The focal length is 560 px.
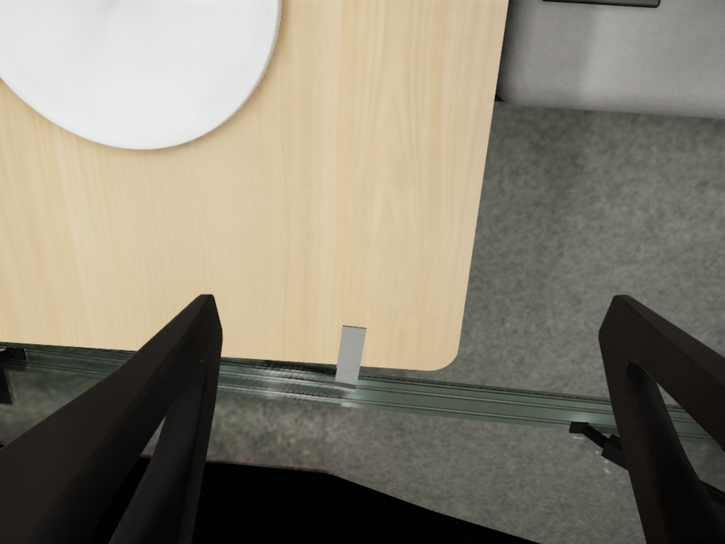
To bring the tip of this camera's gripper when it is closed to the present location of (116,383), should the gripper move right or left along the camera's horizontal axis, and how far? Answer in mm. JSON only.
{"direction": "left", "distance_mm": 51}

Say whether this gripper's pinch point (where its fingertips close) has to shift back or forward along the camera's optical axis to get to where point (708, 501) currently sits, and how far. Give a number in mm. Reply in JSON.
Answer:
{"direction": "back", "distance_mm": 21}

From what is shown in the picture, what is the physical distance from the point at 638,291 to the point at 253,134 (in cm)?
96.9

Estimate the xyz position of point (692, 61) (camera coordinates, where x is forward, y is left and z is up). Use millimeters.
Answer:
(746, -439, 279)

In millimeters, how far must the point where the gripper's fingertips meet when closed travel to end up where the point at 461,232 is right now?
301

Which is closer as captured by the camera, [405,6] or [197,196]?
[405,6]

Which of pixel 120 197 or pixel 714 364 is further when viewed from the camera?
pixel 120 197

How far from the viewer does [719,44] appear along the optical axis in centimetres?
73.5

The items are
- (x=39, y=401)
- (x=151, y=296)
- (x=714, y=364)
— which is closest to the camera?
(x=714, y=364)

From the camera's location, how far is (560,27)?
2.412 feet

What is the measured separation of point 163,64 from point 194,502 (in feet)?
1.07

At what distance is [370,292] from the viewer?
447mm

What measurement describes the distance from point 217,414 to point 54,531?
132.7cm

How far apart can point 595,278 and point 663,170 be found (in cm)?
23.4

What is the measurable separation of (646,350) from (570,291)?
108.0 centimetres

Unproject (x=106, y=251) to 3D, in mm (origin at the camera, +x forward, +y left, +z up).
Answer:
(443, 202, 17)

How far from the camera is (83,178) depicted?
1.369 feet

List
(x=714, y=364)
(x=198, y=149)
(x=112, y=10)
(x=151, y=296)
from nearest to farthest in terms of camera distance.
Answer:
(x=714, y=364)
(x=112, y=10)
(x=198, y=149)
(x=151, y=296)

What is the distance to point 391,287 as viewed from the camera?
17.51 inches

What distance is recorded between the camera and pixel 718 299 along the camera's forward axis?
111.9 centimetres

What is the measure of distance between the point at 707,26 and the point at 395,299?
608 millimetres

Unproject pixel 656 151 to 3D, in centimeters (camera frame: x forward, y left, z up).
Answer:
(99.6, -52.3, 21.5)

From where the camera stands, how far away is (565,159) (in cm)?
101.1

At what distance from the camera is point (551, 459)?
132.7cm

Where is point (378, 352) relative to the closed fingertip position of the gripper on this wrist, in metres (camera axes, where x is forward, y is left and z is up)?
(0.343, -0.002, -0.058)

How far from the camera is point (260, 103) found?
15.20 inches

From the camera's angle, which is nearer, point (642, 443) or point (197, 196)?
point (642, 443)
